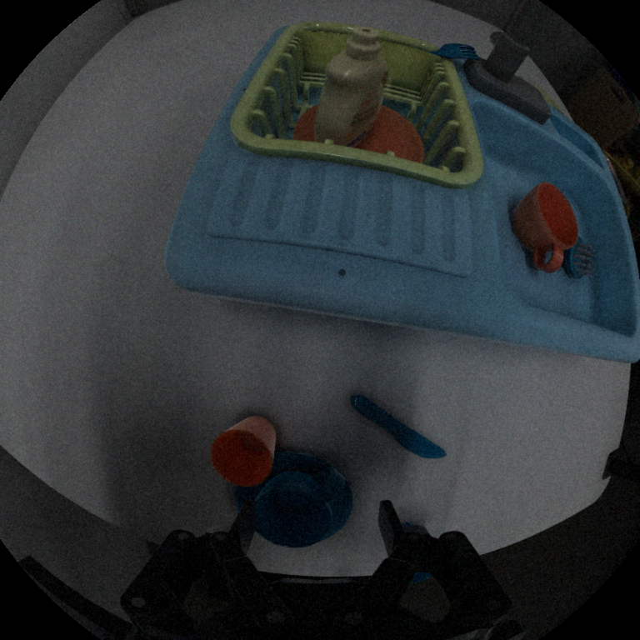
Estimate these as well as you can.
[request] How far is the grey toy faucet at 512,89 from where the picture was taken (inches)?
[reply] 4.6 inches from the camera.
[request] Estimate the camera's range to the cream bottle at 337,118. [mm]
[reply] 127 millimeters, roughly.
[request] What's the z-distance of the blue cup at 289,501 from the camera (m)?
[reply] About 0.187 meters.
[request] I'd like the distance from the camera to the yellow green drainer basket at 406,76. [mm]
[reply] 154 millimeters, roughly.
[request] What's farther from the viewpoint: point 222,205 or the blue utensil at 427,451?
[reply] It's the blue utensil at 427,451.
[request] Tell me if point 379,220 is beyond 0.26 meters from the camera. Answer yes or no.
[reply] no
